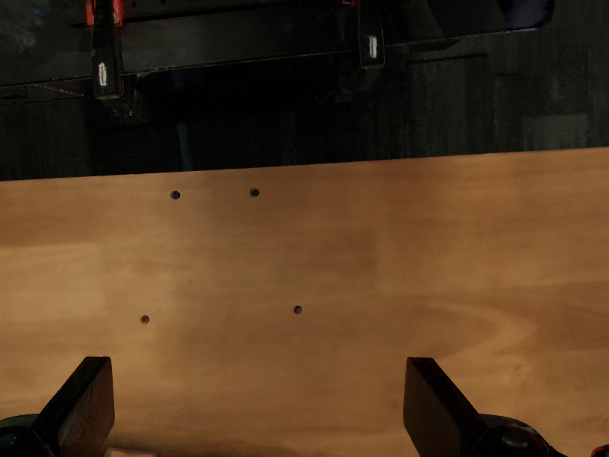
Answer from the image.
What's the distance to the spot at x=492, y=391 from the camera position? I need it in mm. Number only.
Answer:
568
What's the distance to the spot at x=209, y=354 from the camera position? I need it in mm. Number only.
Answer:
516
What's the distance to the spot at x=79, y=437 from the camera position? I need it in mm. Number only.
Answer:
111
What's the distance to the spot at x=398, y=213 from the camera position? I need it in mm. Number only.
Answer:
533
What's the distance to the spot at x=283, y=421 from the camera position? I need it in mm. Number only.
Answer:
535
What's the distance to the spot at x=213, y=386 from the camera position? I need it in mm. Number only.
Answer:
520
